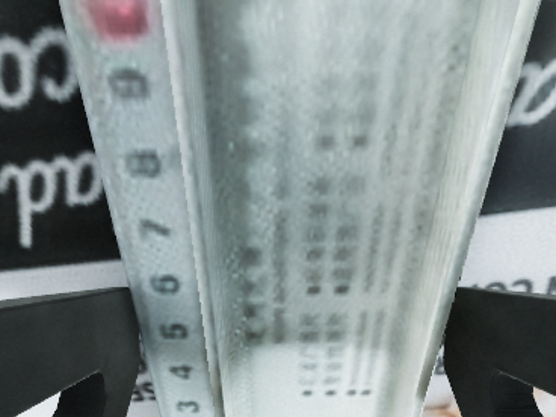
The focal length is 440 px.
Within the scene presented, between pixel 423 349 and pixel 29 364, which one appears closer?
pixel 29 364

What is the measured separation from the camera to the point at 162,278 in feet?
0.213

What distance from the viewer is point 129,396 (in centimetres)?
6.6

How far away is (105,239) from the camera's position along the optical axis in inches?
3.03

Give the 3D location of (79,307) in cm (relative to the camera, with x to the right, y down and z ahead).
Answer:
(-2.3, 1.1, 4.9)

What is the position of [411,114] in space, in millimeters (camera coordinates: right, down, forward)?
(16, -11, 52)

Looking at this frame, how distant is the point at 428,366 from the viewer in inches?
2.51

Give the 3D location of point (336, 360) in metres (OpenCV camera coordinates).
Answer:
(0.010, 0.026, 0.076)

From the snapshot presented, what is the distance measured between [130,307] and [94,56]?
0.038 m

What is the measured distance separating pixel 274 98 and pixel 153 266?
3.1 centimetres

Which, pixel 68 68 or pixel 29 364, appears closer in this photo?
pixel 29 364

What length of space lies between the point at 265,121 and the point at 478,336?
0.041 metres

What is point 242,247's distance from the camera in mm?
62

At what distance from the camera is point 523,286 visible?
0.082 m

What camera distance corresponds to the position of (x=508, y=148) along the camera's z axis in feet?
0.219

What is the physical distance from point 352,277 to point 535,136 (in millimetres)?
35

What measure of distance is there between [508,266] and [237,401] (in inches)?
2.17

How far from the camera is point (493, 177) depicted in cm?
7.0

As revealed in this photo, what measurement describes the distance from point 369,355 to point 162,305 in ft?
0.117

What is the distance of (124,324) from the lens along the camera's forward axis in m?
0.064

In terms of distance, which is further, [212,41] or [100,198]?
[100,198]
